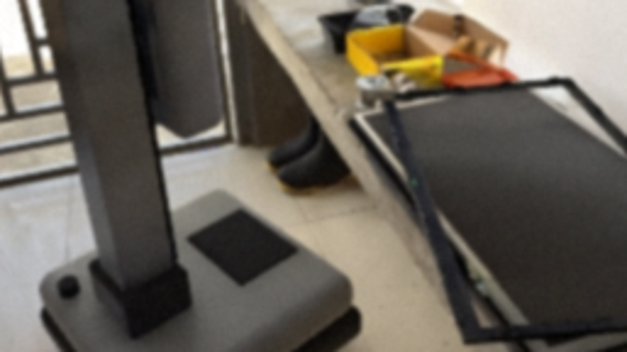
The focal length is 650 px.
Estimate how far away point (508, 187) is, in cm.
77.8
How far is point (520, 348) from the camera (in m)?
0.580
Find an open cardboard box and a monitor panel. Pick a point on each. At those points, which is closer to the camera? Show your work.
Open cardboard box: at (430, 30), depth ≈ 131.0 cm
Monitor panel: at (511, 160), depth ≈ 82.9 cm
Compare the depths: 82.9 < 131.0
Answer: monitor panel
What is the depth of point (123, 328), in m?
1.152
